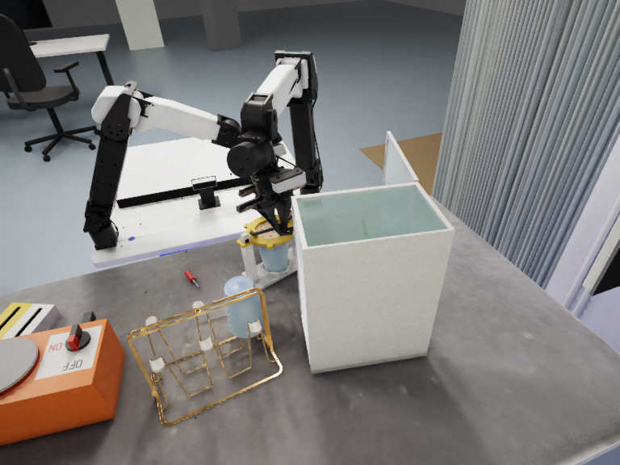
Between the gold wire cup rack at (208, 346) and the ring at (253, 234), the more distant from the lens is the ring.
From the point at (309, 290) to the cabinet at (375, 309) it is 5.1 in.
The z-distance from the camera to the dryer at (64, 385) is 24.1 in.
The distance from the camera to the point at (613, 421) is 25.1 in.
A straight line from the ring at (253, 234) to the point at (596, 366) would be 28.2 in long.
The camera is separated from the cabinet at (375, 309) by 25.5 in.
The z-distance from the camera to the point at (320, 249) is 21.6 in.
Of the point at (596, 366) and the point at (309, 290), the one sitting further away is the point at (596, 366).
